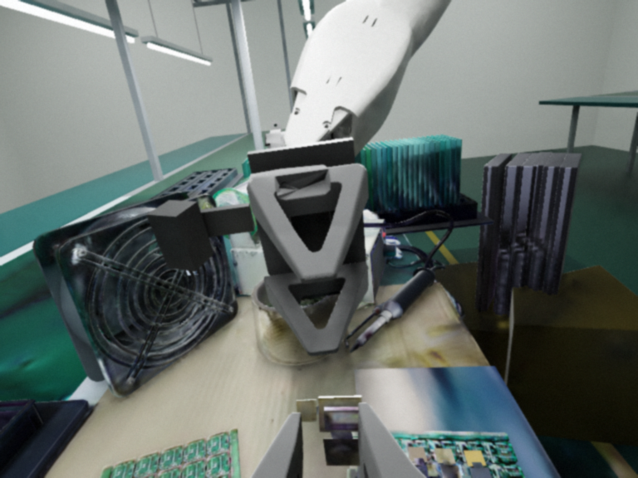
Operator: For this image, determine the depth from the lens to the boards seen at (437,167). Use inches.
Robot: 25
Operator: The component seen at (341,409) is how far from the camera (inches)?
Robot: 4
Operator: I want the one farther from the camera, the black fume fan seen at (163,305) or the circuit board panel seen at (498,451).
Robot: black fume fan
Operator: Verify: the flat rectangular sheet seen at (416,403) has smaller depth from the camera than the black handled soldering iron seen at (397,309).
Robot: Yes.
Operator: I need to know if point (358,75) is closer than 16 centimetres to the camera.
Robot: No.
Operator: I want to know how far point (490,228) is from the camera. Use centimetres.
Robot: 108
